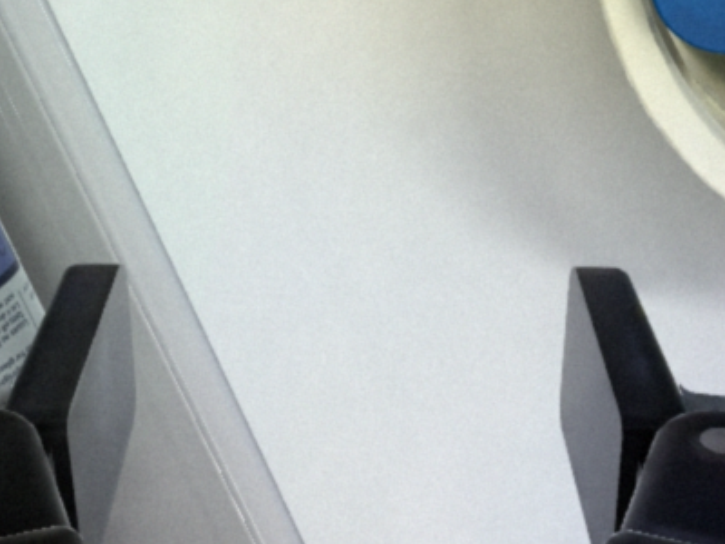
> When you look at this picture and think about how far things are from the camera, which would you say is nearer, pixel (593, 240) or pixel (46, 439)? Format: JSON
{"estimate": "pixel (46, 439)"}
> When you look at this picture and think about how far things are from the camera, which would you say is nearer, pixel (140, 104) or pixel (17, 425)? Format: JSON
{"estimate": "pixel (17, 425)"}
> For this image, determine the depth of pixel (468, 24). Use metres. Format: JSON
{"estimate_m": 0.312}
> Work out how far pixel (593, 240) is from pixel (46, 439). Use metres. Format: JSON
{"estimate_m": 0.217}
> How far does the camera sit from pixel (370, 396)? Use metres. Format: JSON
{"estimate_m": 0.333}
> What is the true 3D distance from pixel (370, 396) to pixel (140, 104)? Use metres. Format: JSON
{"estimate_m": 0.089}
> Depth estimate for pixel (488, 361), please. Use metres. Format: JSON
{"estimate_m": 0.334}
